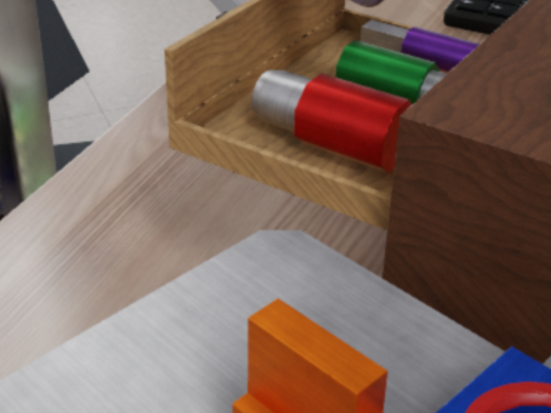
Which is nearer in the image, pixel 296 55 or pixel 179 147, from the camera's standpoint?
pixel 179 147

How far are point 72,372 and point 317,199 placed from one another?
0.170 m

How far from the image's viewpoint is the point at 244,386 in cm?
20.7

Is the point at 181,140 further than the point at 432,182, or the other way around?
the point at 181,140

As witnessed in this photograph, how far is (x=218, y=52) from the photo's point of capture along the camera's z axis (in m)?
0.396

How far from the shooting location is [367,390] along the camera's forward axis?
0.511 ft

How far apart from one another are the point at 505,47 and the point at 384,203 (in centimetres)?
7.7

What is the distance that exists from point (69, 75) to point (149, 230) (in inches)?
70.38

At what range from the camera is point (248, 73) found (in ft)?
1.385

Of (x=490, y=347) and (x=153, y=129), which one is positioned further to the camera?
(x=153, y=129)

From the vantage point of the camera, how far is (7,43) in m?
0.889

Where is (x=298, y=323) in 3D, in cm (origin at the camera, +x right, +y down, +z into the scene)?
(0.4, 2.1, 16.7)

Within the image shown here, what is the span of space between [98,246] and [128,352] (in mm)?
251

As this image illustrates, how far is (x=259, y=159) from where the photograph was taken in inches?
14.54

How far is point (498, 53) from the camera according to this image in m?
0.355

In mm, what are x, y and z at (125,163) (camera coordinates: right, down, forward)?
(-84, -24, 521)

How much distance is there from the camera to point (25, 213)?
480mm
